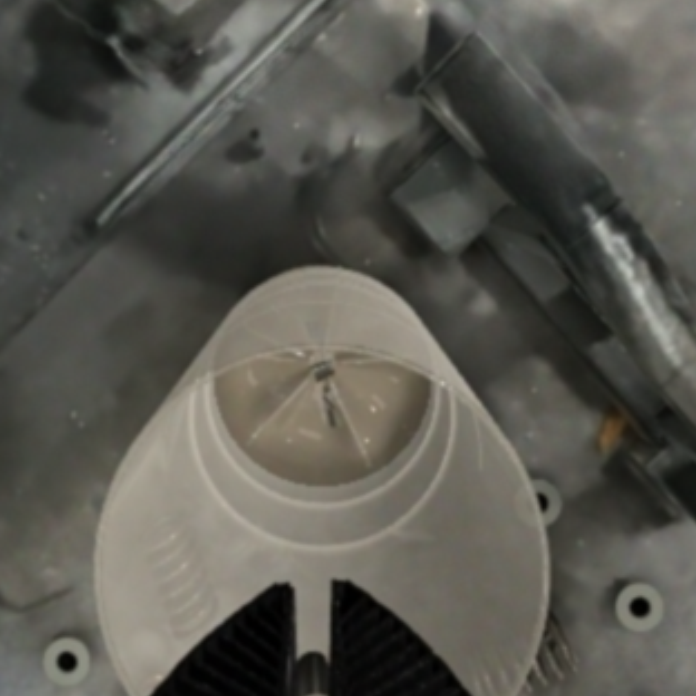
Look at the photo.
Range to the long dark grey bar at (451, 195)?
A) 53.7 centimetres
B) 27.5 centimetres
B)
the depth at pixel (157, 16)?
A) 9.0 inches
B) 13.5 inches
A)
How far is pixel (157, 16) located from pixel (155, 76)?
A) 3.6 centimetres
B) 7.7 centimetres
A)
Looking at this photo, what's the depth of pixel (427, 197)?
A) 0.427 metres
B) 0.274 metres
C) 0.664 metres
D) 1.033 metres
B)
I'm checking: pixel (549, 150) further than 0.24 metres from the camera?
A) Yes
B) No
B)
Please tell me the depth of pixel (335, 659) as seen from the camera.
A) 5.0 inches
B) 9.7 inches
A)
